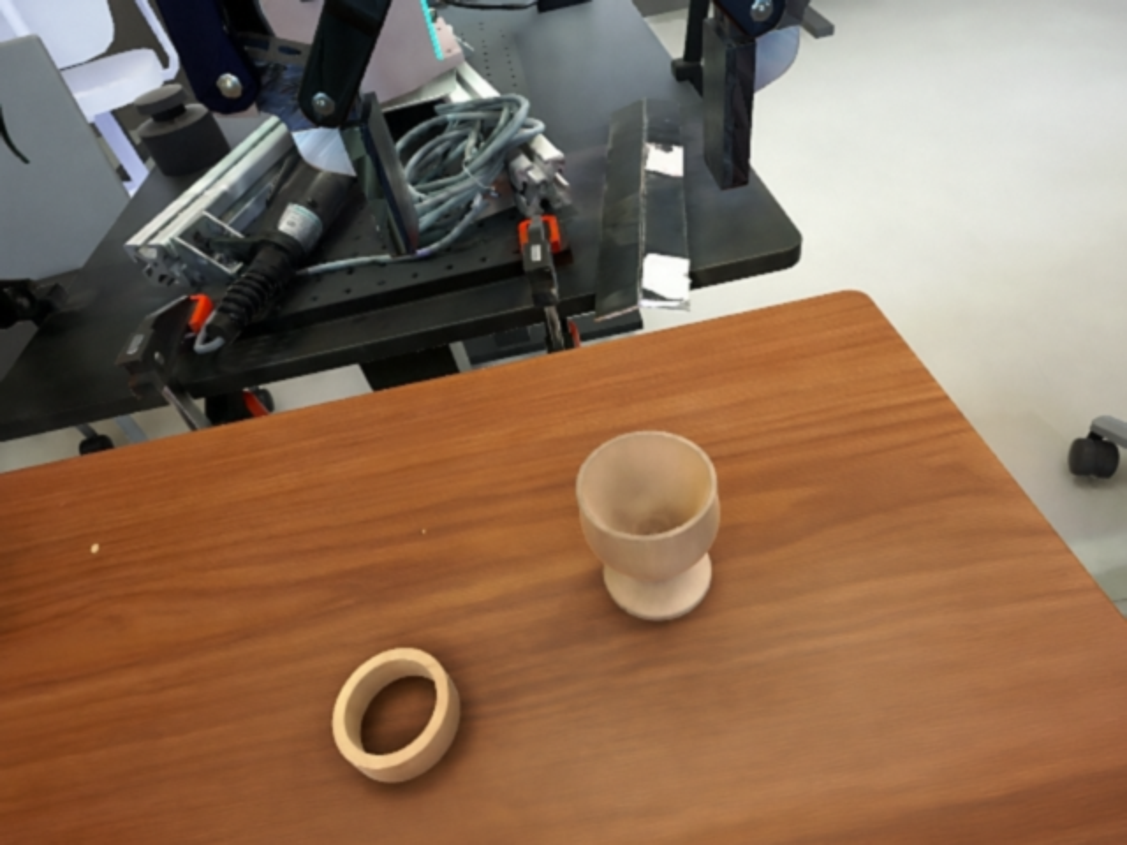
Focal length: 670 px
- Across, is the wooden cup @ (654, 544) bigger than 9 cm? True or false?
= false
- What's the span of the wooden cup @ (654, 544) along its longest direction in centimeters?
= 6.9
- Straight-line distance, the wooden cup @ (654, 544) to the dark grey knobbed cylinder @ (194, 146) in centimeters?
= 74.7
